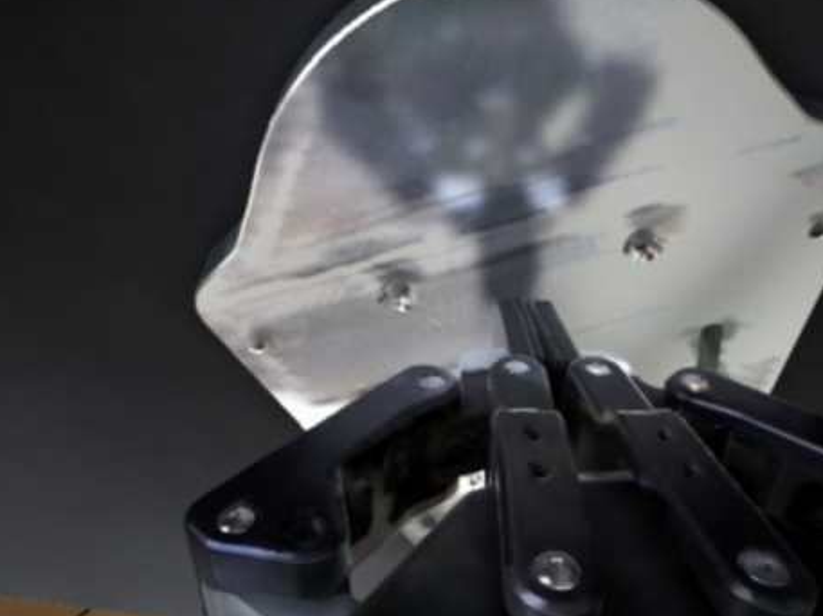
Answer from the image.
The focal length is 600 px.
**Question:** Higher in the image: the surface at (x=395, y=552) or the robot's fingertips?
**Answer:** the robot's fingertips

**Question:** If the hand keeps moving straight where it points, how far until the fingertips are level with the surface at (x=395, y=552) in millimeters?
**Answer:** 83 millimetres

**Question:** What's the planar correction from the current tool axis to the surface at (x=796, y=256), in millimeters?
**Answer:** right: 78 millimetres and up: 20 millimetres

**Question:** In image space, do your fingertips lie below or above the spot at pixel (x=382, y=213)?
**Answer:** below

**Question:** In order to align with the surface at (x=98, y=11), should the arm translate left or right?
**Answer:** left

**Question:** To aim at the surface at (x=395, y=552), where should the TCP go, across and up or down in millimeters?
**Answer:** left: 41 millimetres and down: 170 millimetres

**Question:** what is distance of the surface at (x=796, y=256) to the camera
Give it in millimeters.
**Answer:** 170 millimetres

